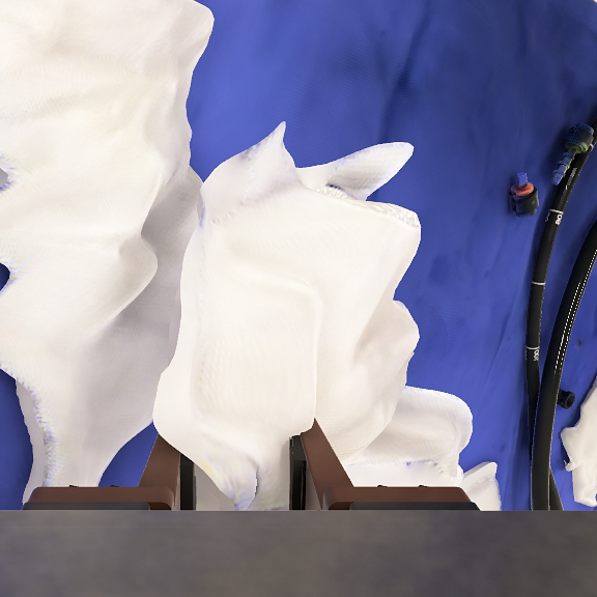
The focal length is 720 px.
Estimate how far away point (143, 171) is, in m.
0.27
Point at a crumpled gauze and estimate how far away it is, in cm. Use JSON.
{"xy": [277, 259], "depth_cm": 19.8}
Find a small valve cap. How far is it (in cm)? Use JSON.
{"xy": [526, 204], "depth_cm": 46.9}
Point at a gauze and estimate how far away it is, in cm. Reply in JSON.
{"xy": [585, 443], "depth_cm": 62.3}
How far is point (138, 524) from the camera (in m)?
0.12
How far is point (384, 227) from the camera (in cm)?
19.9
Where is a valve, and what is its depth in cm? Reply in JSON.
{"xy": [570, 142], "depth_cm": 48.6}
